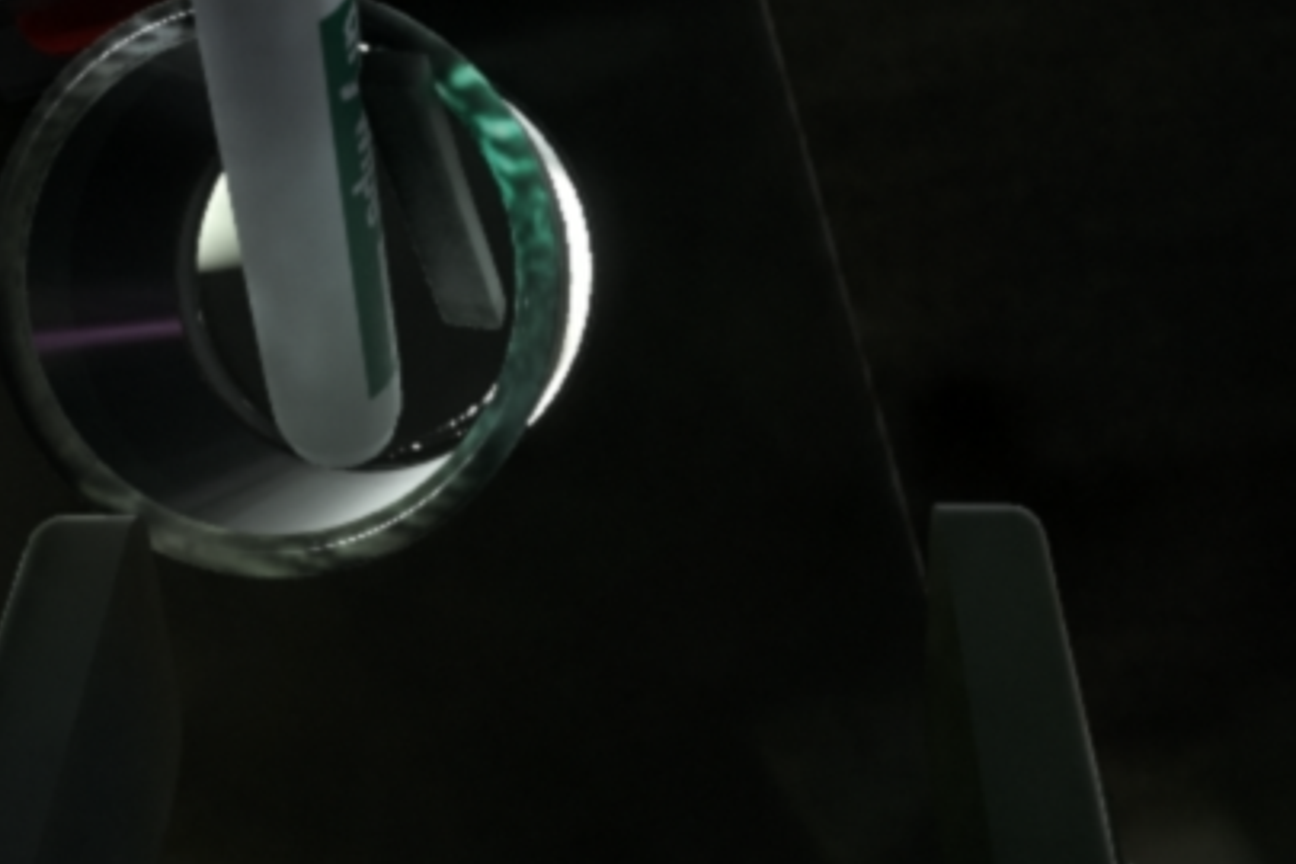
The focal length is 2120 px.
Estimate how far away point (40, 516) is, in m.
0.29
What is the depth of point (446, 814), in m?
0.28
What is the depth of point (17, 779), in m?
0.11
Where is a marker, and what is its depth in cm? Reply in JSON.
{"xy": [299, 280], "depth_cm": 23.4}
